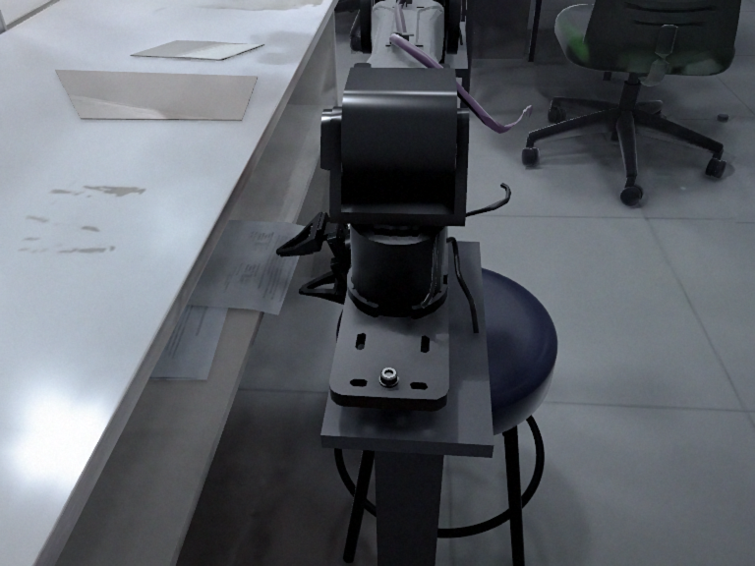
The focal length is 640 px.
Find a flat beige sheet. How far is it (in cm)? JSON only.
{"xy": [211, 94], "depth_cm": 81.1}
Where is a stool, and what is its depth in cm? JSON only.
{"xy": [519, 393], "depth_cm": 81.1}
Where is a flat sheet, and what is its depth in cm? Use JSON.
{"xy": [171, 50], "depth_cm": 94.5}
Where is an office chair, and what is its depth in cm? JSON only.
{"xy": [599, 45], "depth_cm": 177.6}
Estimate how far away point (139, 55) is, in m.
0.931
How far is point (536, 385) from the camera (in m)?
0.826
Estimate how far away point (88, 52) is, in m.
0.951
